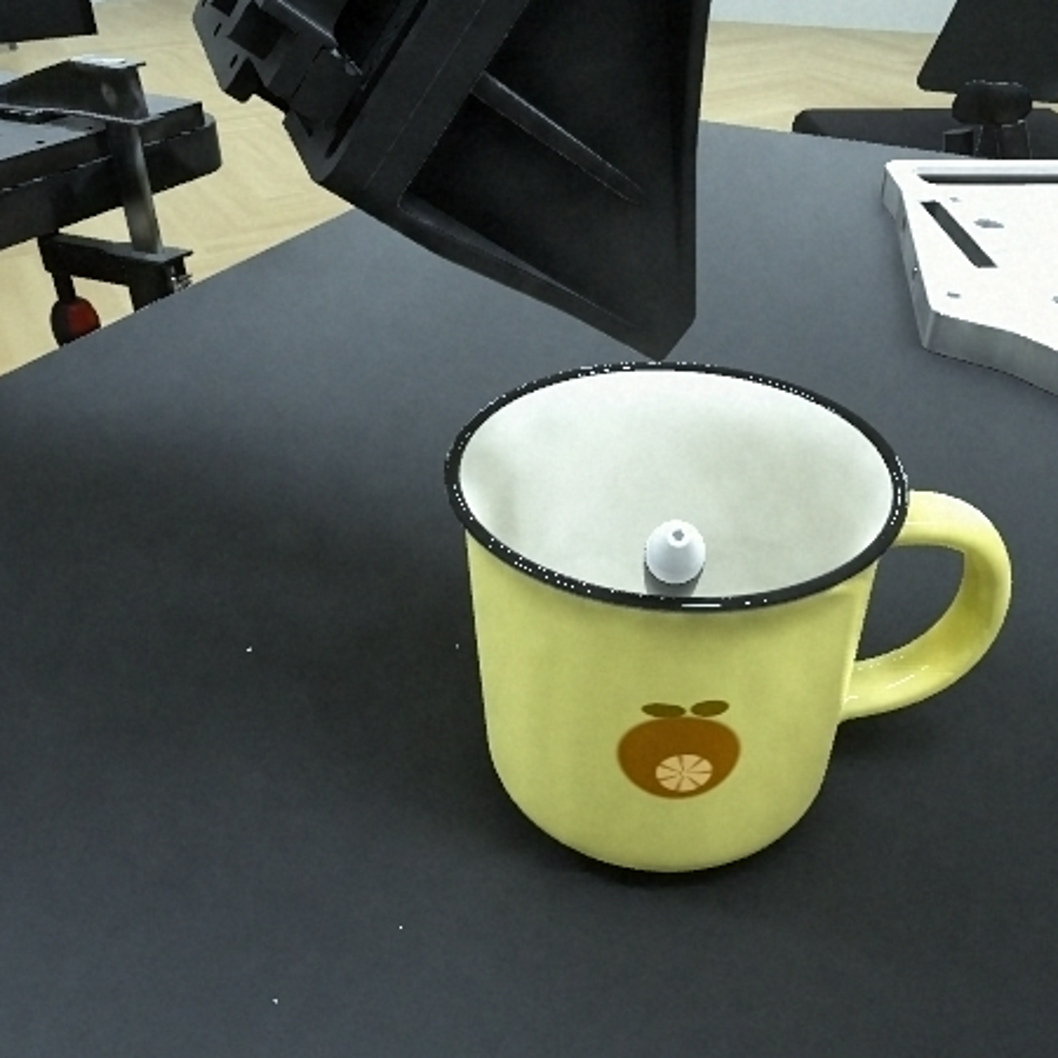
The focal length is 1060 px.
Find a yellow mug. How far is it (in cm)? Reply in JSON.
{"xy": [560, 546], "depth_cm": 27.8}
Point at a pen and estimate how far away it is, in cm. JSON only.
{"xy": [680, 558], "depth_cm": 16.9}
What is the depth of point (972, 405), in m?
0.43
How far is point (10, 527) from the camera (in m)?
0.36
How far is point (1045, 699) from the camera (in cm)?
29.0
